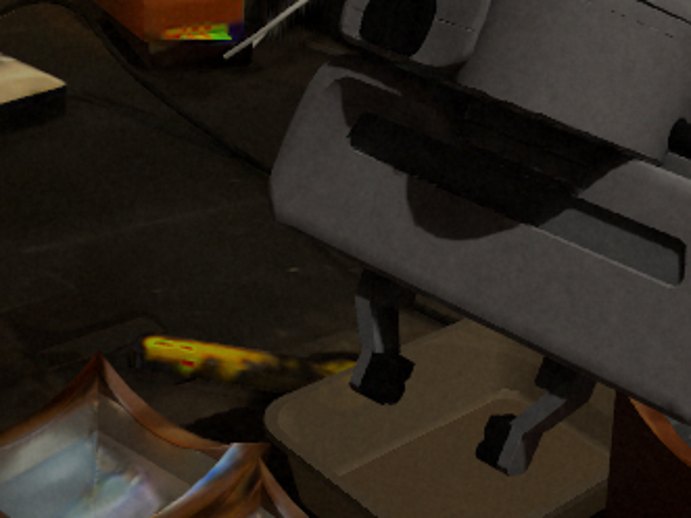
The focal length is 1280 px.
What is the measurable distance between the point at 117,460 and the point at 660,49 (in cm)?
25.8

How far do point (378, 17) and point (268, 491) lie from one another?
0.574ft

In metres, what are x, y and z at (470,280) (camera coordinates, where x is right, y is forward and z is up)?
(0.044, 0.452, -0.008)

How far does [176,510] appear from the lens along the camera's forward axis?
450mm

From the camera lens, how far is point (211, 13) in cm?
113.3

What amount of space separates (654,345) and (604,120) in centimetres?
7.5

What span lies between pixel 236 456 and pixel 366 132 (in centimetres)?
13.0

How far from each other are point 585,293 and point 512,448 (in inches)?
2.47

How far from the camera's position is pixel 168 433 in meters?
0.495

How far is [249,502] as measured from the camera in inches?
17.82

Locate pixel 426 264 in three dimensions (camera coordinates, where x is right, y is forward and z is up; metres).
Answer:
(0.030, 0.463, -0.002)

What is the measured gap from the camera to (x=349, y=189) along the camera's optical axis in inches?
19.07

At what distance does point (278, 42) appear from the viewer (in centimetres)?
122.4

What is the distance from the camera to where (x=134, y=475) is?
499 mm

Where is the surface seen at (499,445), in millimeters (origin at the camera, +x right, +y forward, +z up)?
(55, 451, -66)

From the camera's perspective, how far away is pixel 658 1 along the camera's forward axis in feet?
1.344

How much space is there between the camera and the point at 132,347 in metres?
0.722
